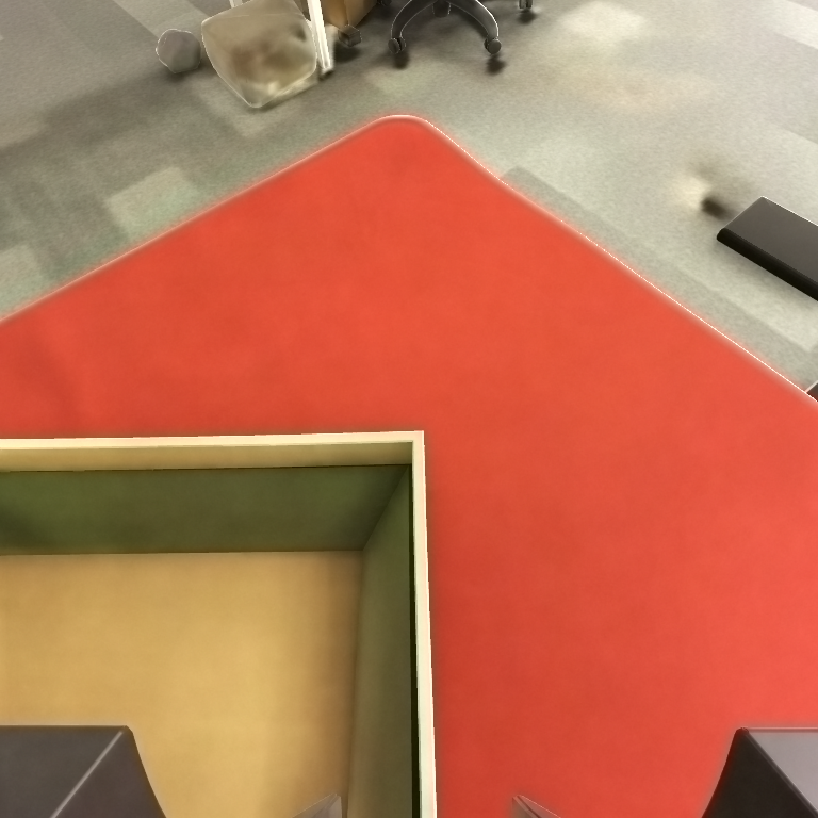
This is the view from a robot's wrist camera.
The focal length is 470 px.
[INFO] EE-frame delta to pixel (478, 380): right: 0.034m / up: 0.093m / forward: 0.181m
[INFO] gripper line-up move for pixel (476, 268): right: 0.038m / up: 0.164m
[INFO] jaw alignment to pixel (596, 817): right: 0.070m / down: 0.068m
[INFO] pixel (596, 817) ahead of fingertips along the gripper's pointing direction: 0.054m
